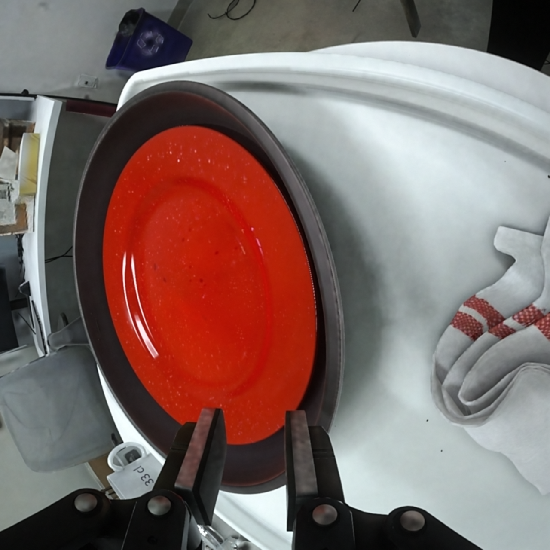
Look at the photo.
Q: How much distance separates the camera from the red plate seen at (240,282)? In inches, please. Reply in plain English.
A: The camera is separated from the red plate seen at (240,282) by 7.2 inches.
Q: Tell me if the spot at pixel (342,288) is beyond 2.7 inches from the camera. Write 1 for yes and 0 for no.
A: 1
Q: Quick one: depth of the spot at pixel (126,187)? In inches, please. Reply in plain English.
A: The spot at pixel (126,187) has a depth from the camera of 8.8 inches.
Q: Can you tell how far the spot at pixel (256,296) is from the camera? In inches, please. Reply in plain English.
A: By my estimate, the spot at pixel (256,296) is 6.9 inches from the camera.
